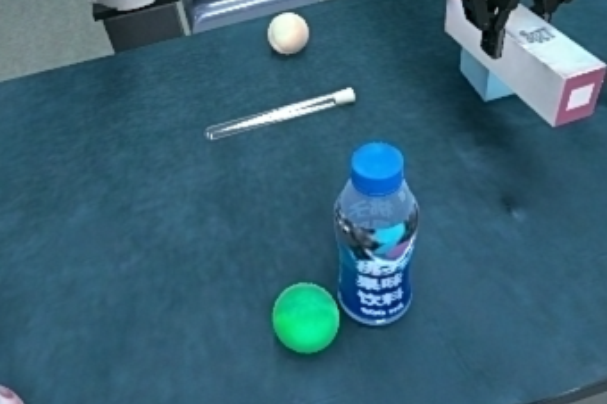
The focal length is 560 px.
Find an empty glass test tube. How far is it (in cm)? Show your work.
Location: (332, 102)
Opposite edges: (205, 135), (344, 96)
Size in pixels = √((344 - 205)² + (135 - 96)²) = 144 px
Real size ≈ 19.8 cm
Distance = focal length · real size / size in pixels = 560 · 19.8 / 144 = 77.0 cm
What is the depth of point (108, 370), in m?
0.549
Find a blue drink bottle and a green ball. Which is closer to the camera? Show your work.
Blue drink bottle: at (381, 224), depth ≈ 43.1 cm
Green ball: at (300, 311), depth ≈ 50.0 cm
Comparison: 43.1 < 50.0
Closer: blue drink bottle
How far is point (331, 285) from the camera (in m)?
0.582
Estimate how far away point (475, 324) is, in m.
0.528
